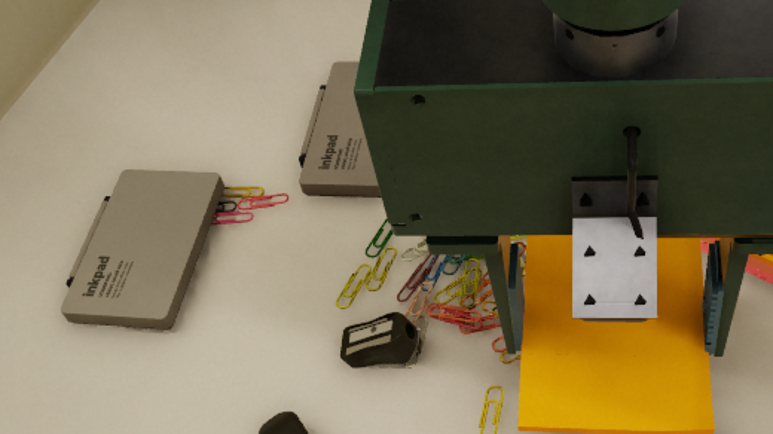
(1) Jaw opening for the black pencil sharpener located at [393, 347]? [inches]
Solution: 0.9 inches.
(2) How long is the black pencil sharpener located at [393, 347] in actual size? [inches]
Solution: 1.5 inches.
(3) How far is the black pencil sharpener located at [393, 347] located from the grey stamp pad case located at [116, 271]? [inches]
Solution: 6.3 inches.
